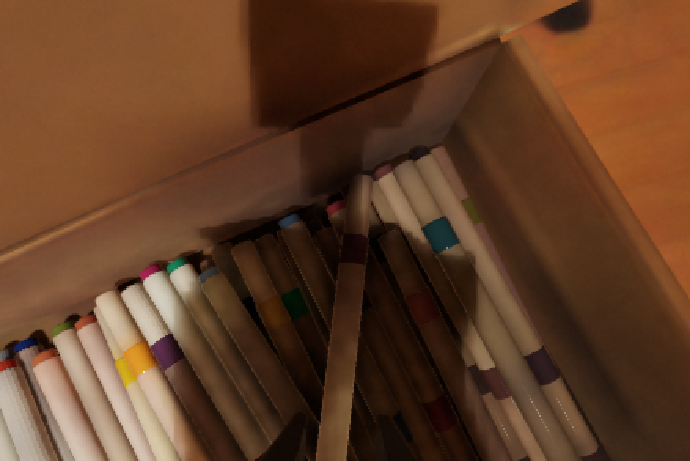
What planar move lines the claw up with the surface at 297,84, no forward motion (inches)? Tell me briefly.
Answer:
Approximately 0.5 inches left and 3.4 inches up.
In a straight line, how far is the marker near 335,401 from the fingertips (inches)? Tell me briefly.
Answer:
About 1.6 inches straight-line.
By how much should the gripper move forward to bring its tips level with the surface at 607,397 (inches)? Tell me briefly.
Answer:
1.7 inches.
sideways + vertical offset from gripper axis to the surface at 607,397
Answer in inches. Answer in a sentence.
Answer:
It's 3.7 inches right and 0.8 inches down in the gripper's frame.
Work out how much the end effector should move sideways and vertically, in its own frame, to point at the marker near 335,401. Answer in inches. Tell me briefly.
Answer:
Shift 0.1 inches left and 0.8 inches down.
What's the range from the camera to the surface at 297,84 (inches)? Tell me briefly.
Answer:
Maybe 4.1 inches.
